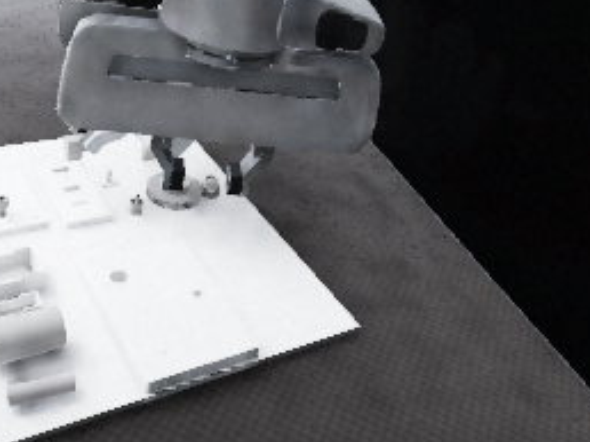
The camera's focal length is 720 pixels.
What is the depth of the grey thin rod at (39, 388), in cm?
51.4
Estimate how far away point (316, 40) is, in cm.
41.2
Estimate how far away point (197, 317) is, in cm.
63.1
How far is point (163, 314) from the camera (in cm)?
62.7
